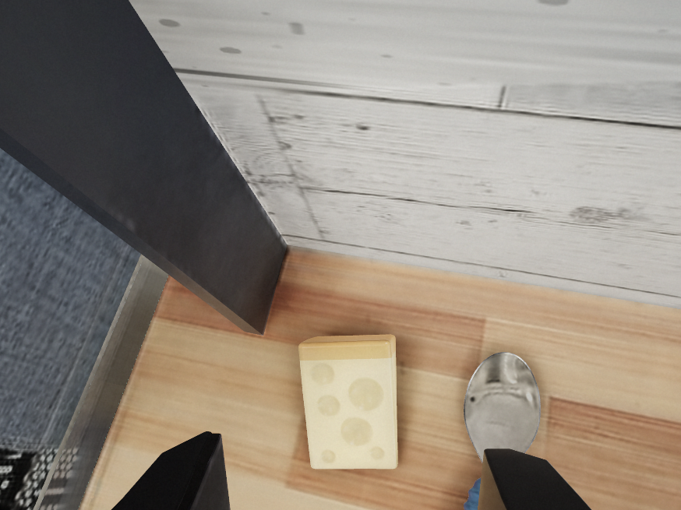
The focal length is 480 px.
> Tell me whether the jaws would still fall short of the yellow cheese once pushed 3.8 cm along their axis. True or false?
True
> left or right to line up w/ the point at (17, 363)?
Left
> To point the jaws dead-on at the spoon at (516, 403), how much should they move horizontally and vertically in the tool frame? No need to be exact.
Right by 7 cm; down by 4 cm
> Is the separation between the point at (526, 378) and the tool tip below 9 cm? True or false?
False
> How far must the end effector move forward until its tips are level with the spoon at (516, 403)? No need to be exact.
9 cm
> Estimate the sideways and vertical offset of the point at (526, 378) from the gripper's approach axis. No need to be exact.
Right by 7 cm; down by 3 cm
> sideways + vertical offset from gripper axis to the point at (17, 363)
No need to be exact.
Left by 14 cm; down by 3 cm
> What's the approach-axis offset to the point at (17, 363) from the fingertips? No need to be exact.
10 cm
